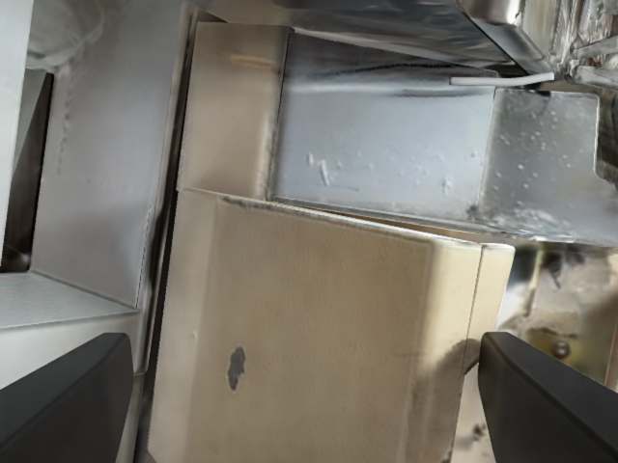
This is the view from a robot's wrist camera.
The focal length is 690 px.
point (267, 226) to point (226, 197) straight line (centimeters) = 1.7
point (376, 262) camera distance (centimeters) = 12.2
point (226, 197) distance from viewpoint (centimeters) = 15.7
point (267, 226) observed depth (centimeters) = 14.5
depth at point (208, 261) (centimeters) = 16.1
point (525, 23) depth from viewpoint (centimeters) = 11.7
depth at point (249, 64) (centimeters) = 17.0
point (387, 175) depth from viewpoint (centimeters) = 16.6
